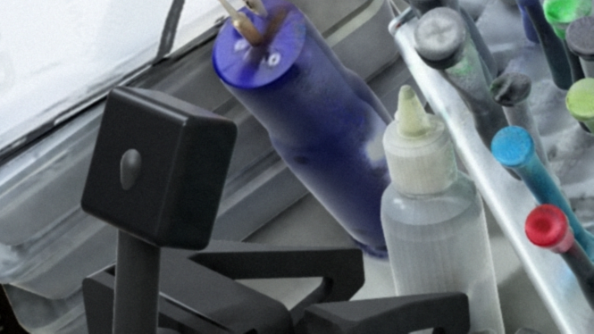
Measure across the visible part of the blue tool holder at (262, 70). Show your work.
True size ≈ 3.5 cm
Opposite edges: (261, 123), (338, 59)
Apparent size = √((338 − 261)² + (123 − 59)²) = 100 px
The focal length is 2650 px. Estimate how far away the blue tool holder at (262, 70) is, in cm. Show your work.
Distance = focal length × true size ÷ apparent size = 2650 × 3.5 ÷ 100 = 92.8 cm
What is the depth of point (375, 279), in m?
0.98
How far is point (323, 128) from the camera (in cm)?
91.9
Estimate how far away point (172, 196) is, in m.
0.80
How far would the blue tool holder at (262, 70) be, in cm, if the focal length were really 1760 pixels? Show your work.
Distance = focal length × true size ÷ apparent size = 1760 × 3.5 ÷ 100 = 61.6 cm
